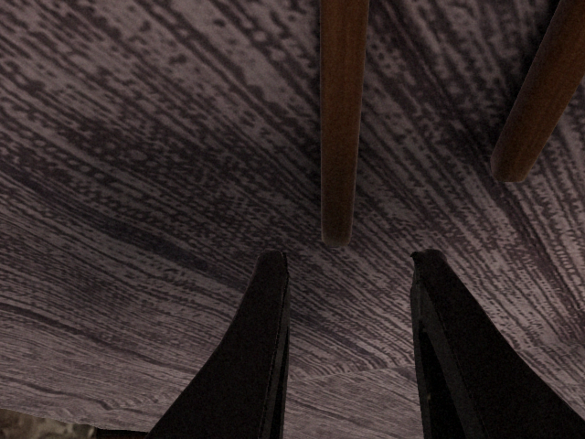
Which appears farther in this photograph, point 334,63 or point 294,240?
point 294,240

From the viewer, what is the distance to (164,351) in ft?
0.883

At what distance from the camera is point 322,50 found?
10.1 cm

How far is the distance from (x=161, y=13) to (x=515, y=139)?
0.065 meters

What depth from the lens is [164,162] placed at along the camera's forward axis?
144mm

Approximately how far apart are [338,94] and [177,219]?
0.237ft

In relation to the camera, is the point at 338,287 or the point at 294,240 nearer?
the point at 294,240

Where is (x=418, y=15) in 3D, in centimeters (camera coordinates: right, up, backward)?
(2.0, 3.2, -10.5)

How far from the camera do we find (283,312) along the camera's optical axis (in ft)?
0.371

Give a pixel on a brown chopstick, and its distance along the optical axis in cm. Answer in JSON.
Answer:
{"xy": [560, 60], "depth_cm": 10.1}

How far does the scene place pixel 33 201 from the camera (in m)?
0.155

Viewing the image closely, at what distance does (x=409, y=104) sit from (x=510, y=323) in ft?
0.461

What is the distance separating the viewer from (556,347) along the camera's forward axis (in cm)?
26.8

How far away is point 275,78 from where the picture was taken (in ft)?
0.390

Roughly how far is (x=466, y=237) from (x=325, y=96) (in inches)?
3.23

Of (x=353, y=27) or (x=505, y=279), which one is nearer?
(x=353, y=27)

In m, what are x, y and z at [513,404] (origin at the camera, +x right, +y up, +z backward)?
(0.029, -0.024, -0.088)

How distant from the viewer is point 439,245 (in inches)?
7.13
